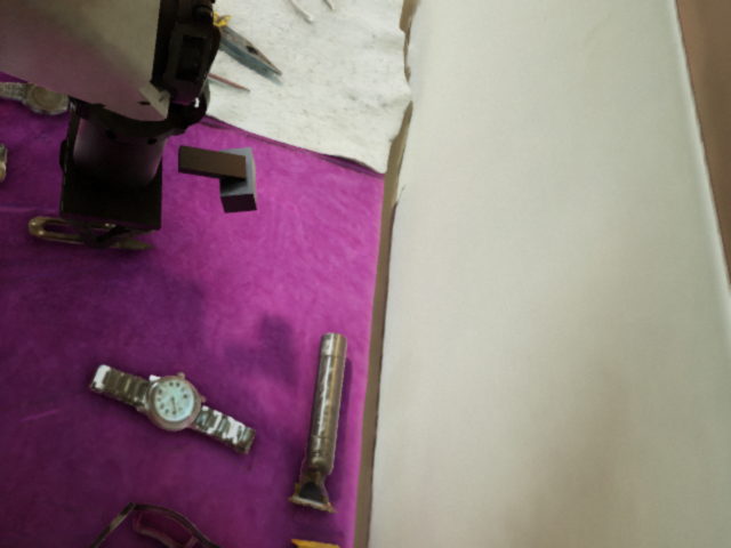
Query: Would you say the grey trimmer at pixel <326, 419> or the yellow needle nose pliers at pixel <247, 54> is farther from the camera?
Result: the yellow needle nose pliers
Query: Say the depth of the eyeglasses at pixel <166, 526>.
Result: 59.4 cm
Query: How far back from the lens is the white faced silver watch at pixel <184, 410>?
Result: 64.7 cm
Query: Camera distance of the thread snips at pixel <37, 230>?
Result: 67.3 cm
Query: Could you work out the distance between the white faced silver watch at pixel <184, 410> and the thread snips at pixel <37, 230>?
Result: 18.1 cm
